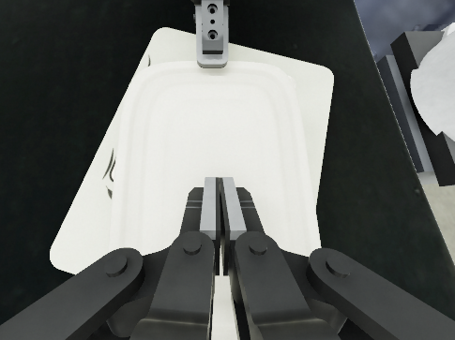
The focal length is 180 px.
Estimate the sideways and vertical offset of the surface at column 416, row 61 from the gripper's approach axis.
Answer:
Right 21.2 centimetres / up 6.9 centimetres
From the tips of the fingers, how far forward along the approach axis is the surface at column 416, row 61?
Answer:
14.9 centimetres
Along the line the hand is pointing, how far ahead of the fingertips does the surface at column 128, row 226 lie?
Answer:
1.0 centimetres
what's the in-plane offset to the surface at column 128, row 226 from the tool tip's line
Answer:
Left 5.3 centimetres / down 2.6 centimetres
